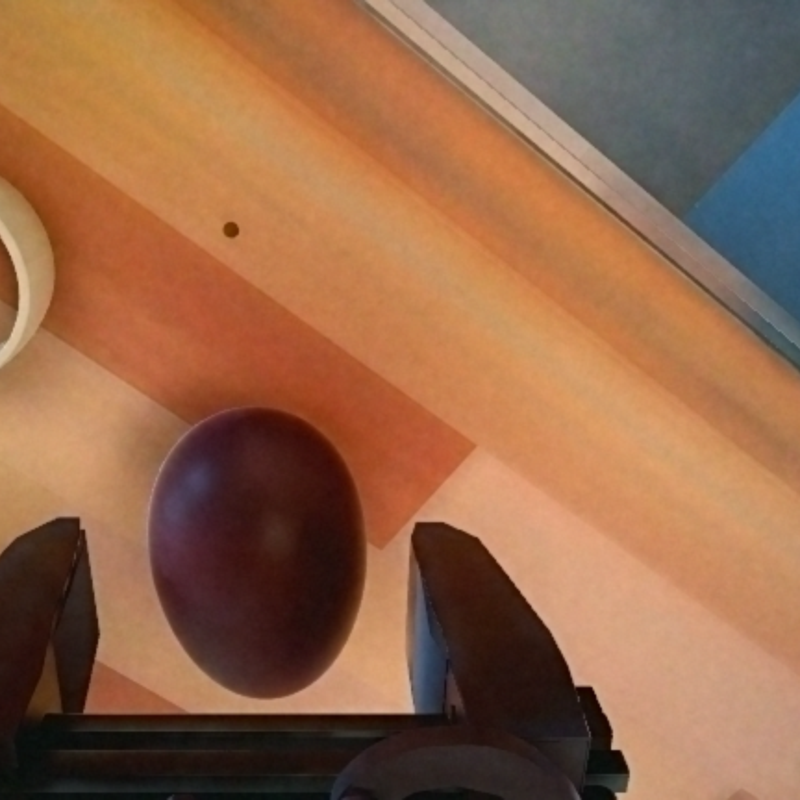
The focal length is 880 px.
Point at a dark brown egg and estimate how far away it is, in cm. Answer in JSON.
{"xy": [300, 530], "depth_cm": 14.0}
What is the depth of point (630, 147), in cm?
67.3
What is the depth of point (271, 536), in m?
0.14
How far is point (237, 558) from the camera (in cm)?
13.8
